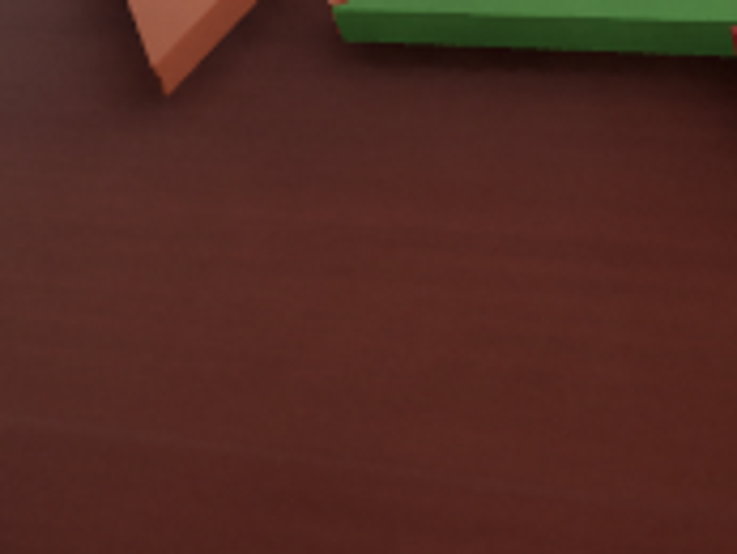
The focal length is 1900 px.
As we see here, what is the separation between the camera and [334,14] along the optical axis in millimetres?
236

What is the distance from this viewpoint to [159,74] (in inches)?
9.36

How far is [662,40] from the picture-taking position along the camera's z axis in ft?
0.696

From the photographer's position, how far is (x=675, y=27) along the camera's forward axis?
0.689 feet

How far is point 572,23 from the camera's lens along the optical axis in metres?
0.217
